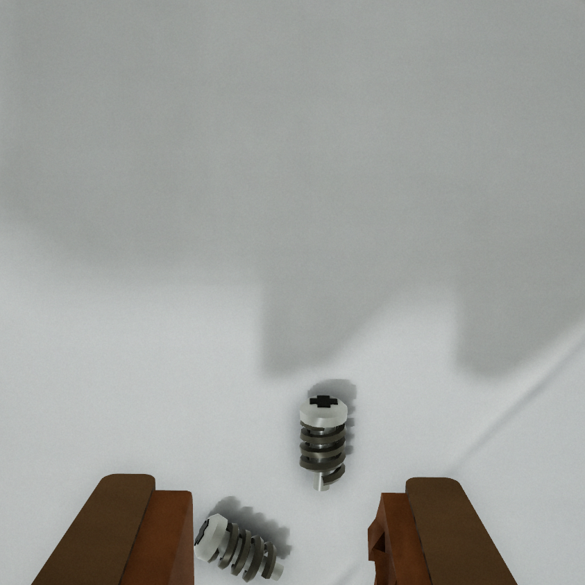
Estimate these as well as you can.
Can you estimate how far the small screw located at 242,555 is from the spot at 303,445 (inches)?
0.6
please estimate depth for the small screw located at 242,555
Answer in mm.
95
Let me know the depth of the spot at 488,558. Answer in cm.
5.5
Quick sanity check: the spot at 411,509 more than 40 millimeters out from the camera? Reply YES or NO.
YES
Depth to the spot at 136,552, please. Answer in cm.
5.6
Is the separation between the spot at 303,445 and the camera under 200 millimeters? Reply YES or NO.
YES
